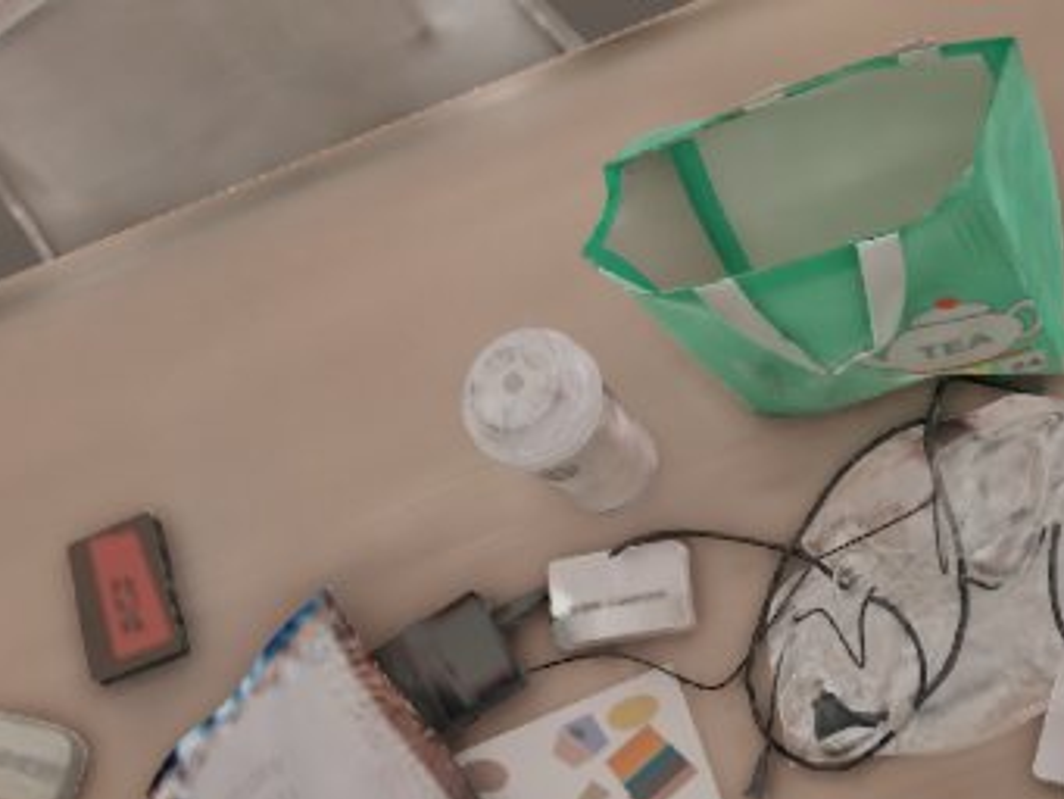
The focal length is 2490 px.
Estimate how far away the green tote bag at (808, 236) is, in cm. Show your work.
Real size ~ 30.5 cm
Edge pixels: (596, 271), (1057, 197)
Apparent size = sqrt((1057 - 596)**2 + (271 - 197)**2) = 467 px
Depth = focal length * real size / apparent size = 2490 * 30.5 / 467 = 162.6 cm
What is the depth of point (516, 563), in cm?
179.9
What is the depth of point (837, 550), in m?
1.708
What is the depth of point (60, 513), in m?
1.920
